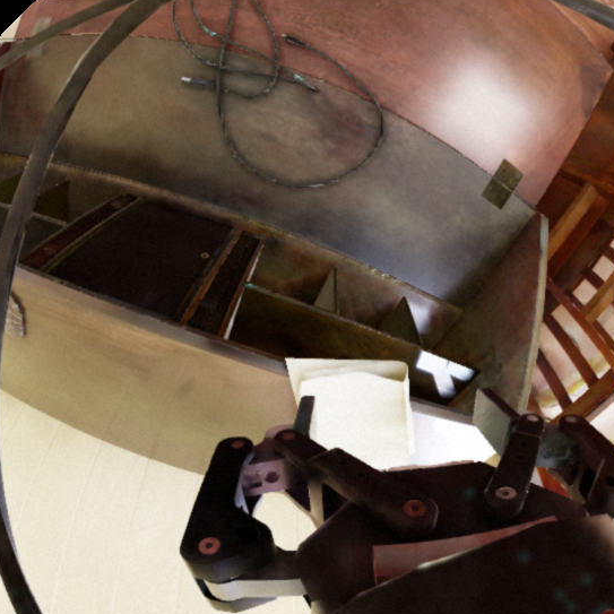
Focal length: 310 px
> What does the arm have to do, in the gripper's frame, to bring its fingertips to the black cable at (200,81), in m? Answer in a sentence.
Move the gripper 0.202 m left, 0.321 m up and 0.185 m forward.
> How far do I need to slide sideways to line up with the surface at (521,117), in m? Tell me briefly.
Roughly 0.234 m right for the surface at (521,117).
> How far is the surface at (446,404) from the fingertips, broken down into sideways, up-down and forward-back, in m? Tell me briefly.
Should be 0.149 m right, 0.147 m down and 0.291 m forward.
